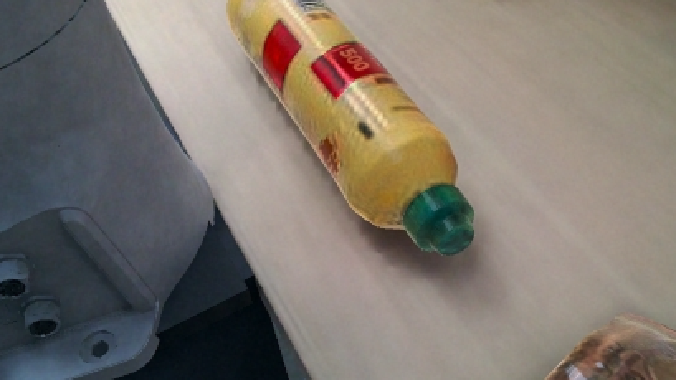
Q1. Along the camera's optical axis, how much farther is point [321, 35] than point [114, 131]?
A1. 9.9 cm behind.

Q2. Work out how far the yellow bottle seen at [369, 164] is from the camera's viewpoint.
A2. The yellow bottle seen at [369, 164] sits about 31.5 cm away.

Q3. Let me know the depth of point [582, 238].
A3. Roughly 33.7 cm.

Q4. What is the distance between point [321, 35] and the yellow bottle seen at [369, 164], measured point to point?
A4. Roughly 9.7 cm.

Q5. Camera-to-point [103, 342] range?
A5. Close to 30.5 cm.

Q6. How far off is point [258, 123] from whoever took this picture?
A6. It's roughly 41.3 cm from the lens.

